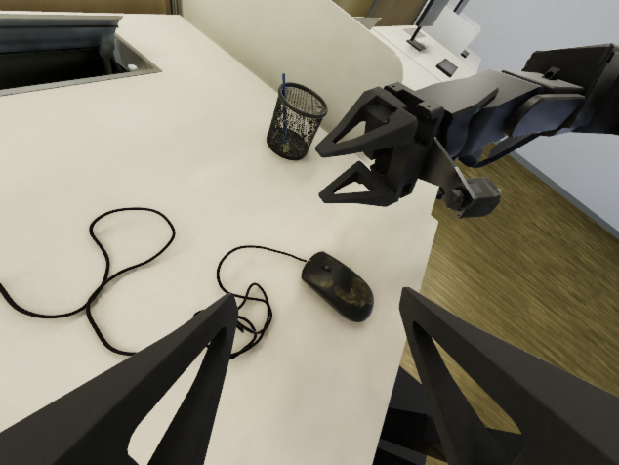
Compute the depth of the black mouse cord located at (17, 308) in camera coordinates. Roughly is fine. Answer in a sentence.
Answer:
The black mouse cord located at (17, 308) appears at a camera distance of 0.18 m.
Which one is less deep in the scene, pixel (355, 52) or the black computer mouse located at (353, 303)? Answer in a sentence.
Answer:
In the depth comparison of pixel (355, 52) and the black computer mouse located at (353, 303), the closer one is the black computer mouse located at (353, 303).
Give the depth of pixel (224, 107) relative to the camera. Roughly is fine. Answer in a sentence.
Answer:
Pixel (224, 107) sits 0.43 m from the camera.
